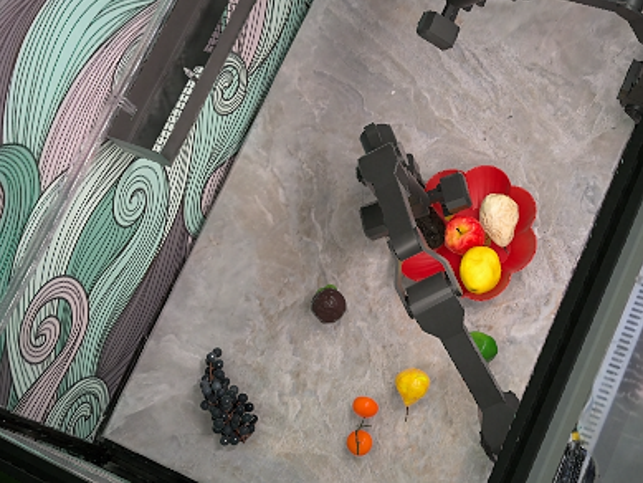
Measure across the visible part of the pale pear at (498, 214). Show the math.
Actual size: about 7.6 cm
Edge pixels: (492, 238), (504, 195)
Apparent size = sqrt((504 - 492)^2 + (238 - 195)^2) = 45 px
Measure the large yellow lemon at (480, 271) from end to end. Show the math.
Actual size: about 8.0 cm
Edge pixels: (480, 246), (480, 294)
Apparent size = 294 - 246 = 48 px
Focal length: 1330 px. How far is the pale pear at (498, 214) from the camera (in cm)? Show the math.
Distance from the camera = focal length * actual size / apparent size = 1330 * 7.6 / 45 = 224.6 cm
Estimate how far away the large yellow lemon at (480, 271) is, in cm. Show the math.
Distance from the camera = focal length * actual size / apparent size = 1330 * 8.0 / 48 = 221.7 cm
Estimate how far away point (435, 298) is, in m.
1.908
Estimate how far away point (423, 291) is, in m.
1.914
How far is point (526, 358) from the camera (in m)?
2.190
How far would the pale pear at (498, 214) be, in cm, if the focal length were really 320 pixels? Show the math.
Distance from the camera = focal length * actual size / apparent size = 320 * 7.6 / 45 = 54.0 cm
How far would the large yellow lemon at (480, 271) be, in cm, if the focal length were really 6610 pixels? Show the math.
Distance from the camera = focal length * actual size / apparent size = 6610 * 8.0 / 48 = 1101.7 cm
